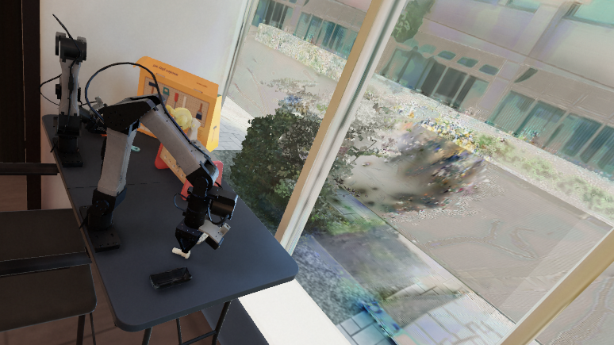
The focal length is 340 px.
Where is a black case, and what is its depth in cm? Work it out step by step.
Pixel: (159, 280)
Opposite edges: (151, 283), (189, 273)
Size in the image = sqrt((189 - 151)**2 + (283 - 273)**2) = 39 px
Real size ~ 10.4 cm
Depth = focal length * real size / size in the image = 340 * 10.4 / 39 = 90.7 cm
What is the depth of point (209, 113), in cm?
152.6
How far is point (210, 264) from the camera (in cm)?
104.2
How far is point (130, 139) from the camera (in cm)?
86.2
